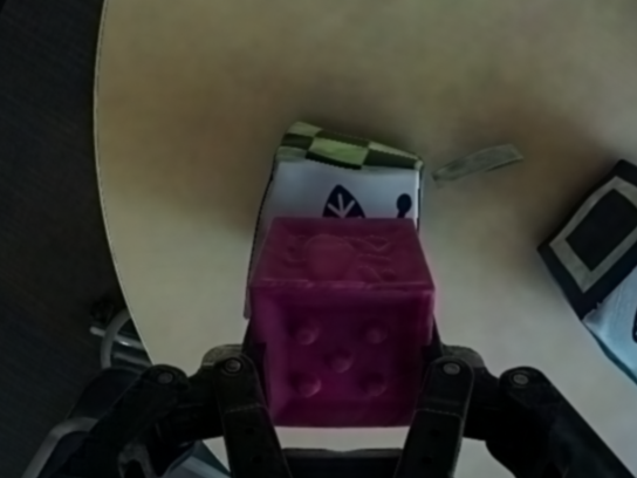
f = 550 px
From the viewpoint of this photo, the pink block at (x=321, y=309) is 16.0 cm away.
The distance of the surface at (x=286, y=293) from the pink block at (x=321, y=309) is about 1.3 cm.
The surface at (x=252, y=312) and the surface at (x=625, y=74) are 24.5 cm apart.
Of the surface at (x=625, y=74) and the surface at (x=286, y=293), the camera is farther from the surface at (x=625, y=74).
